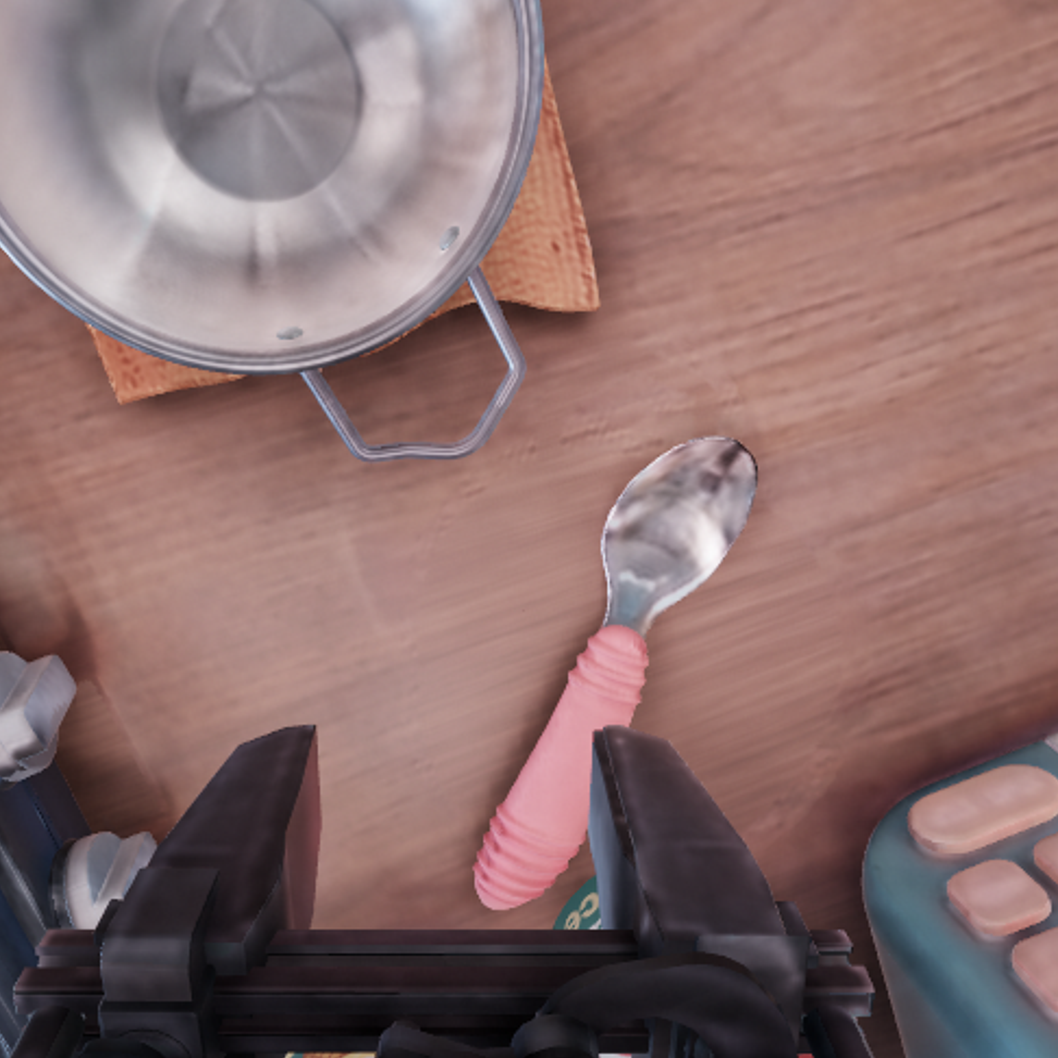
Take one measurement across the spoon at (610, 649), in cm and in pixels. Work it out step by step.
Real span ≈ 12.8 cm
Endpoints: (482, 901), (720, 435)
Apparent span = √((720 - 482)² + (901 - 435)²) = 523 px
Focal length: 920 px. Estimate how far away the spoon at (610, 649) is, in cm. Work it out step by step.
Depth = focal length · real span / apparent span = 920 · 12.8 / 523 = 22.5 cm
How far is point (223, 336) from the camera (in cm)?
16.6
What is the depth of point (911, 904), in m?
0.21
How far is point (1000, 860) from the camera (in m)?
0.21
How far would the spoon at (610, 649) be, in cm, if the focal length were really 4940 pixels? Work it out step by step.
Depth = focal length · real span / apparent span = 4940 · 12.8 / 523 = 120.9 cm
